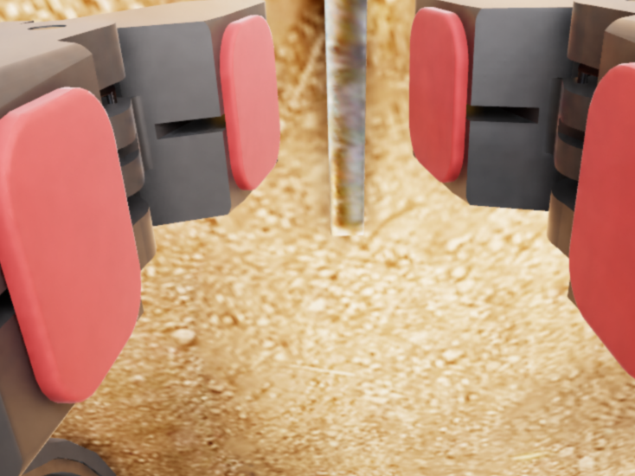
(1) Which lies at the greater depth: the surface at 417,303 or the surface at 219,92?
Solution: The surface at 417,303.
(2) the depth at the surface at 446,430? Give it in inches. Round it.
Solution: Around 12 inches.
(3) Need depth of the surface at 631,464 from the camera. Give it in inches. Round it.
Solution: Around 13 inches.
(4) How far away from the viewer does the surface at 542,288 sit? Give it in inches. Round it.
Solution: Around 10 inches.
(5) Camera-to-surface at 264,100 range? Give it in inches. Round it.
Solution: Around 6 inches.
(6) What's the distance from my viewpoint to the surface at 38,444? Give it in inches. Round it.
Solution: Around 3 inches.
